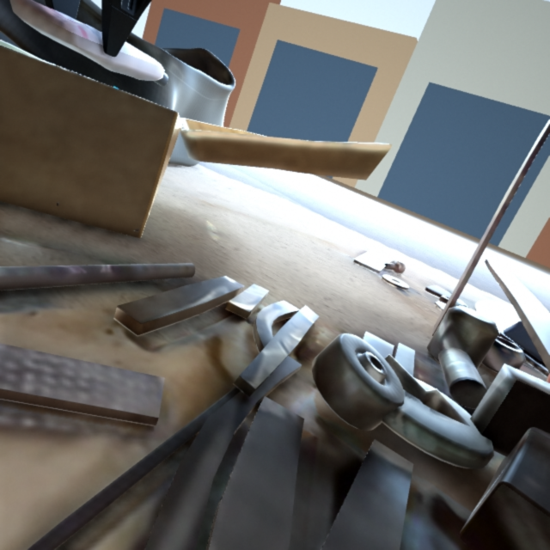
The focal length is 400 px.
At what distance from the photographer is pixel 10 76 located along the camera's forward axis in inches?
11.07

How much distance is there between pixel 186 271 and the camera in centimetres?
29.9

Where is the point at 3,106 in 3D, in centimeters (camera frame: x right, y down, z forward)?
(-19.4, -12.1, 28.7)

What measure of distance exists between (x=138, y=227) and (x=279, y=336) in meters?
0.175

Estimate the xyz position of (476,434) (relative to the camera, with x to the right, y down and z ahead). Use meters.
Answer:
(0.108, 0.085, 0.215)

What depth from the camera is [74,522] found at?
109mm

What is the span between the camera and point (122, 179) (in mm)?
327

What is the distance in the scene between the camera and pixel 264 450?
163mm

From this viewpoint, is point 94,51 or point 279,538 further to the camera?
point 94,51

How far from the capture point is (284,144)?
32.9 cm

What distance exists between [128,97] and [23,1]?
0.106m

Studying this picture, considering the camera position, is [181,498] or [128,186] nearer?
[181,498]

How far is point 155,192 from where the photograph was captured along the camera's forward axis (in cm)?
33.9

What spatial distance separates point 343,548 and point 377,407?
0.241 ft

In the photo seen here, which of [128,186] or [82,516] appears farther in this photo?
[128,186]

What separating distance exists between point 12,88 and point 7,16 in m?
0.450

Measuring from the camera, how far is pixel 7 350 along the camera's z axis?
160 millimetres
